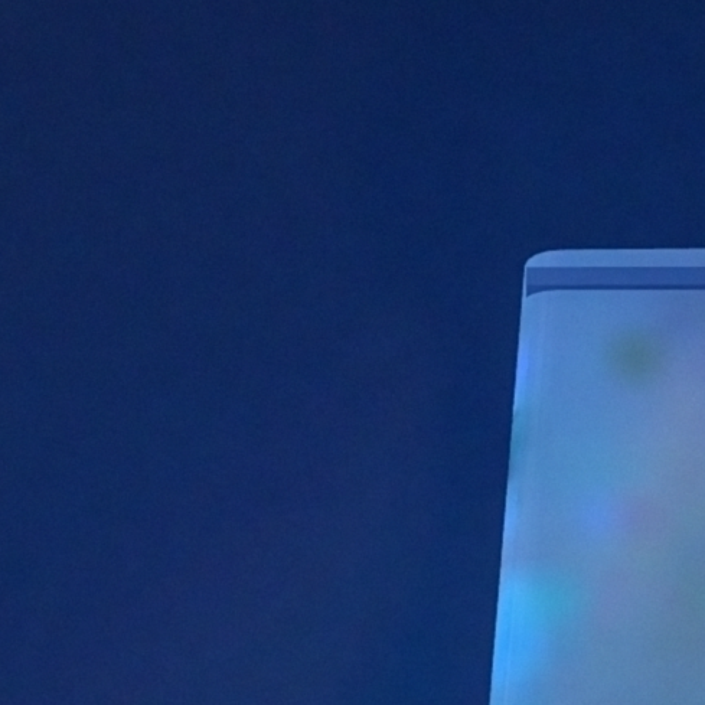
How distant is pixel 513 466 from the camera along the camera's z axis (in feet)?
0.408

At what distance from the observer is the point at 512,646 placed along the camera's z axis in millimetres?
117

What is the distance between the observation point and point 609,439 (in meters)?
0.123

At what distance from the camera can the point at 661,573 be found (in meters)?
0.118

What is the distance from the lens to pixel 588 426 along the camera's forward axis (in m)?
0.124

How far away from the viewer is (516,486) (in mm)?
123

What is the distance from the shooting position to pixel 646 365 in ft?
0.412

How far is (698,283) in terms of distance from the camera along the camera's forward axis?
0.418 ft
